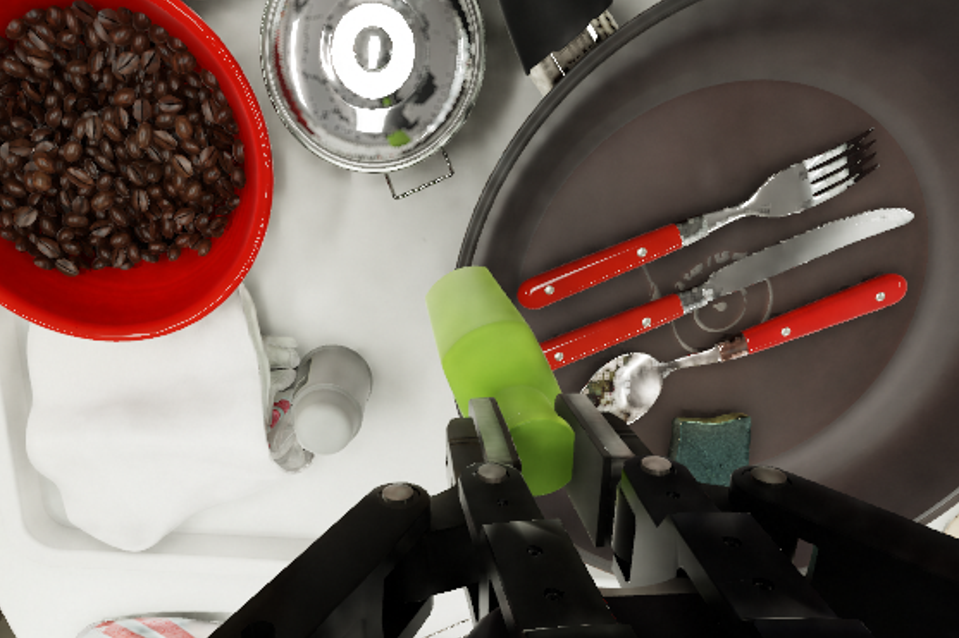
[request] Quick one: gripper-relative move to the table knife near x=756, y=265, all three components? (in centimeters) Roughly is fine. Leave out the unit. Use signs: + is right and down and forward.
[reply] 17, -1, 19
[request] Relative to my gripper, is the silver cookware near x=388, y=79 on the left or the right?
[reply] left
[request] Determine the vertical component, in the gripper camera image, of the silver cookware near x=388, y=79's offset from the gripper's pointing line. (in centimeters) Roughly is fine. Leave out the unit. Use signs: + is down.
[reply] -9
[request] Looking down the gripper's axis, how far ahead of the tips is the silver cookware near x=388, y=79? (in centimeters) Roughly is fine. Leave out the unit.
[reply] 15
